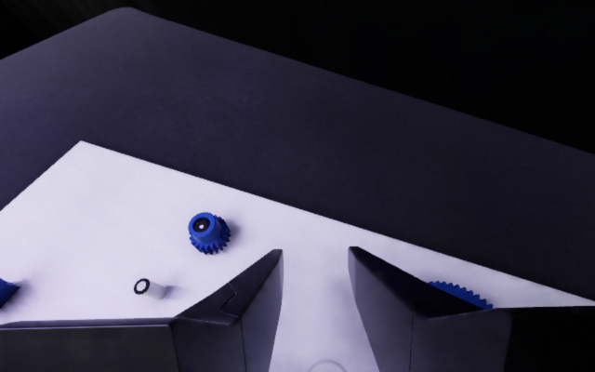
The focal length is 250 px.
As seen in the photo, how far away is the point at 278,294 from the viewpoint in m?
0.087

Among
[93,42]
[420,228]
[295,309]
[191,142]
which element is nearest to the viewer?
[295,309]

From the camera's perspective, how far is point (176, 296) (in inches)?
5.41

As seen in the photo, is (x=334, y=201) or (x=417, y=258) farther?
(x=334, y=201)

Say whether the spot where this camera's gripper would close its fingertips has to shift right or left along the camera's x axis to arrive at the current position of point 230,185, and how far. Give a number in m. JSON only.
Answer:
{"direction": "left", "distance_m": 0.059}

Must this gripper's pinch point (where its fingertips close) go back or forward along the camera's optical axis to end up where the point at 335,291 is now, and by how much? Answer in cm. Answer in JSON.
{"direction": "forward", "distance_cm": 3.1}

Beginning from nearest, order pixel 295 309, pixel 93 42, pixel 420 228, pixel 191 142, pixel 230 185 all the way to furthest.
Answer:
pixel 295 309 → pixel 420 228 → pixel 230 185 → pixel 191 142 → pixel 93 42

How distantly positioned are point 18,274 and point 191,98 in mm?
182

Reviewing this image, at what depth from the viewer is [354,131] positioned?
211 millimetres

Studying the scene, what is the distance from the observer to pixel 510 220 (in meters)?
0.161

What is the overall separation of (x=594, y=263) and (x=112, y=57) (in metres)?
0.468

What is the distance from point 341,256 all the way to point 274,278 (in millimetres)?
74

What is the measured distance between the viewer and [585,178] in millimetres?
177

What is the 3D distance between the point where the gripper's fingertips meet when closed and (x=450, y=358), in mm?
66

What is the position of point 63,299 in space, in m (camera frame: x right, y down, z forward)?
(-0.132, 0.064, 0.139)

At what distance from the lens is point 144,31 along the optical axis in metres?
0.328

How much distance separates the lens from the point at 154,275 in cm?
14.4

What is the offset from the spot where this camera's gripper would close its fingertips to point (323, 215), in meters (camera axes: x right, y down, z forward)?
(0.010, -0.012, 0.064)

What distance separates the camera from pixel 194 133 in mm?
217

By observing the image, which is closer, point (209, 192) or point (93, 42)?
point (209, 192)

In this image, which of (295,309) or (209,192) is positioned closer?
(295,309)

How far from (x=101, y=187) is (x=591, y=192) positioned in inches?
13.72

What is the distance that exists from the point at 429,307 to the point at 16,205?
259 millimetres

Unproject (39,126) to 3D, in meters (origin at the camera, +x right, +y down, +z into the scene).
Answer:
(-0.242, -0.055, 0.230)

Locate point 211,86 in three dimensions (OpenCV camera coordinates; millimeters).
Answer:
(-89, -104, 255)

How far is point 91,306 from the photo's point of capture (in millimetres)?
136
